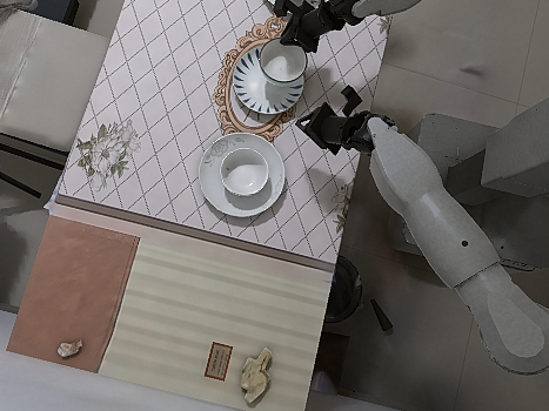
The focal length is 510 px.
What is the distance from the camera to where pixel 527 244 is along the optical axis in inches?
66.54

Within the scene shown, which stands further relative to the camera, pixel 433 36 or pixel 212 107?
pixel 433 36

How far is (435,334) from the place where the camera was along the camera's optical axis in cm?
199.9

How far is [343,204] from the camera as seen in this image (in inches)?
50.28

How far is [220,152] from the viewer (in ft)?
4.120

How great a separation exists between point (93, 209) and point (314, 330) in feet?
1.987

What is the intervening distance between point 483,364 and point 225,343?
125.7cm

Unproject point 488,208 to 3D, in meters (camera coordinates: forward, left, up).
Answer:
(1.811, -0.747, -0.010)

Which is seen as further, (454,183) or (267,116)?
(454,183)

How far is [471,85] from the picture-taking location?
86.34 inches

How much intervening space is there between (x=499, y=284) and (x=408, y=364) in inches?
49.06

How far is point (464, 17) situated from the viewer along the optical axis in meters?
2.245

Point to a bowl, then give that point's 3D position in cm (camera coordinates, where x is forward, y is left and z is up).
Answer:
(273, 69), at (125.8, 0.4, 33.6)

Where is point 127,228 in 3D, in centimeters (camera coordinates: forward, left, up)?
(121.4, 35.5, -5.5)

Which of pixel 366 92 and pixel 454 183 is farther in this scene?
pixel 454 183

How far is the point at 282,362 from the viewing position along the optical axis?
1200mm

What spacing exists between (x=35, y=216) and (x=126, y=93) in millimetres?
906

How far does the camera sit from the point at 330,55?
4.403 ft
